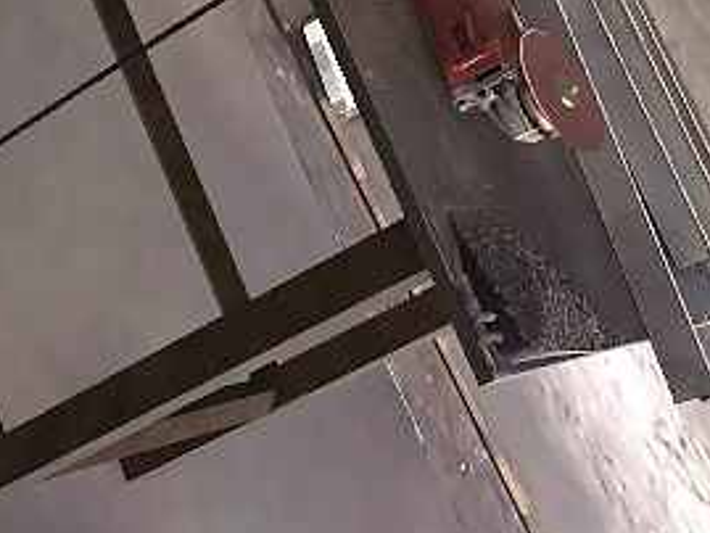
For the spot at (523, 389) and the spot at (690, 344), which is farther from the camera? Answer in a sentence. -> Between the spot at (523, 389) and the spot at (690, 344), the more distant from the lens is the spot at (523, 389).
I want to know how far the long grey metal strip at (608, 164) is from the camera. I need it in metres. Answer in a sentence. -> From the viewpoint of this photo, the long grey metal strip at (608, 164) is 1.56 m away.
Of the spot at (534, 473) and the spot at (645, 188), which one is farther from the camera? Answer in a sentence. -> In this photo, of the spot at (645, 188) and the spot at (534, 473), the more distant one is the spot at (534, 473).
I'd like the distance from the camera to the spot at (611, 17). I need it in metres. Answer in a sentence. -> The picture puts the spot at (611, 17) at a depth of 1.72 m.
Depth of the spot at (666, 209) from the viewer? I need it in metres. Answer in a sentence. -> From the lens, the spot at (666, 209) is about 1.64 m away.
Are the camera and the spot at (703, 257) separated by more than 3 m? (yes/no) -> No.
